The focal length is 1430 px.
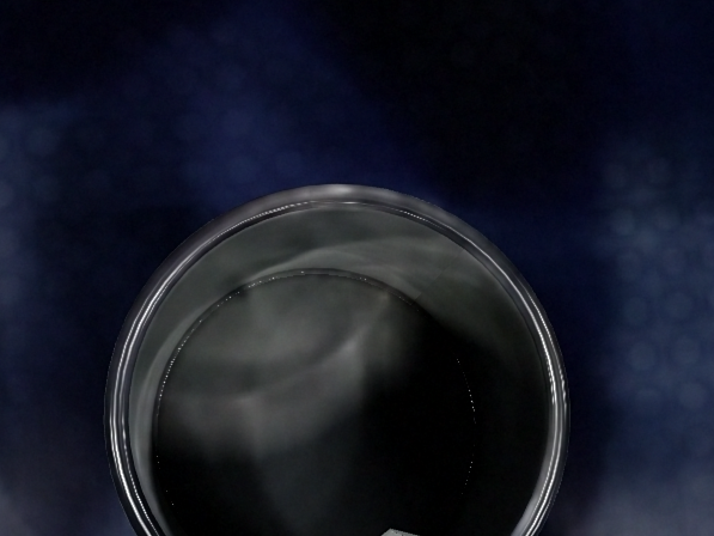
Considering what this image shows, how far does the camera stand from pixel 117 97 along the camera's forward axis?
1008 mm

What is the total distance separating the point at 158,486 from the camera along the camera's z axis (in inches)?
36.78

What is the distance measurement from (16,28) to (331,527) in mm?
405

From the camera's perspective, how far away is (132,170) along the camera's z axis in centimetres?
100.1

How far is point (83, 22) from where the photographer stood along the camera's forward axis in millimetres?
1013

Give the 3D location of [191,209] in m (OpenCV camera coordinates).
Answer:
(-0.113, -0.039, 1.000)

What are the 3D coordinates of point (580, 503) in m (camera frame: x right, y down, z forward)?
(0.158, 0.166, 0.991)

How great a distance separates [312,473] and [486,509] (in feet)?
0.50

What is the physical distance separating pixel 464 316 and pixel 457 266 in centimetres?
9.9

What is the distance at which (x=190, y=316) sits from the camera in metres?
0.94

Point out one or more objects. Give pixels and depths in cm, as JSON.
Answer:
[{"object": "pail", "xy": [353, 388], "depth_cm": 98.6}]

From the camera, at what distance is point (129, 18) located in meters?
1.02

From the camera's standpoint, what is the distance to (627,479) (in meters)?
1.00

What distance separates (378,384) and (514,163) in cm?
18.8

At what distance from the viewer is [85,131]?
1.00 meters
